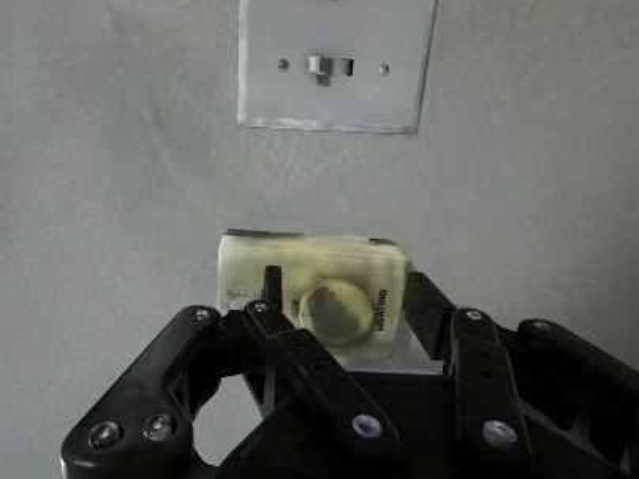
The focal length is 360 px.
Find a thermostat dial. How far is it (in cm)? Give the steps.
Location: (348, 309)
Edges: (312, 286), (362, 336)
Span in pixels = sqrt((362 - 312)**2 + (336 - 286)**2) = 71 px
Physical span ~ 4.4 cm
Depth = focal length * physical span / span in pixels = 360 * 4.4 / 71 = 22.3 cm
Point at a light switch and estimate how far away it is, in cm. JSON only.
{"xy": [344, 65], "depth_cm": 21.7}
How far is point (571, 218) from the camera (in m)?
0.25
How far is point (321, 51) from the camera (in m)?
0.21
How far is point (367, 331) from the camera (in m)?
0.22
